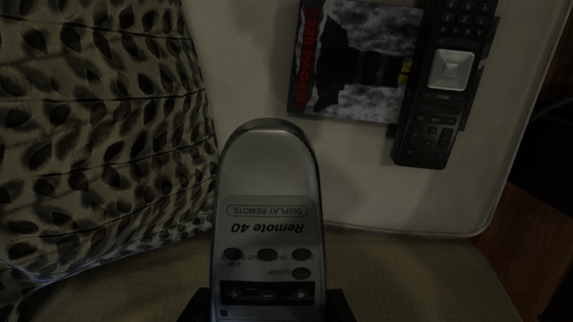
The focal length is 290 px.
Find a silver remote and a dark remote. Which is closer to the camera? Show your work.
Silver remote: pixel (247, 312), depth ≈ 10.6 cm
Dark remote: pixel (455, 43), depth ≈ 22.9 cm
Comparison: 10.6 < 22.9
Answer: silver remote
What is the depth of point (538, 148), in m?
0.356
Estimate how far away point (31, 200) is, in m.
0.179
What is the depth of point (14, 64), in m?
0.161
